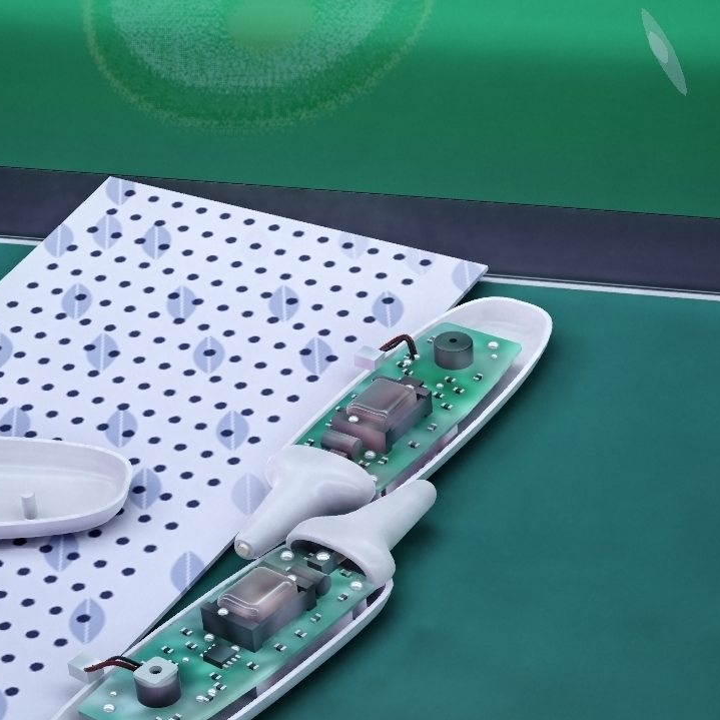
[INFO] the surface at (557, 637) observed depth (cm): 66
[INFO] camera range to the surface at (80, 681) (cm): 66
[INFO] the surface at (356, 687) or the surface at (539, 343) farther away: surface at (539, 343)
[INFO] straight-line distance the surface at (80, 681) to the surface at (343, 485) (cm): 8
